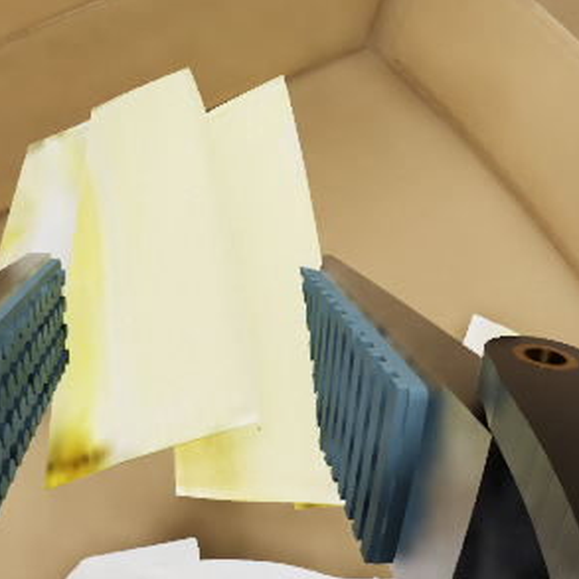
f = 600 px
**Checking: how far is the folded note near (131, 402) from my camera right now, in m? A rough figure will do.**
0.10 m, roughly.

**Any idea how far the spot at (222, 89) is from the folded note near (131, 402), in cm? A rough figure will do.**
It comes to 19 cm.

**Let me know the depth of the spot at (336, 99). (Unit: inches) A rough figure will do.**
Roughly 11 in from the viewpoint.

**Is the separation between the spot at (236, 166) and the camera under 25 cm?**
Yes.

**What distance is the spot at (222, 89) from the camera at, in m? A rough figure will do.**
That's 0.26 m.

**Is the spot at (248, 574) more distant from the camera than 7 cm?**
Yes.

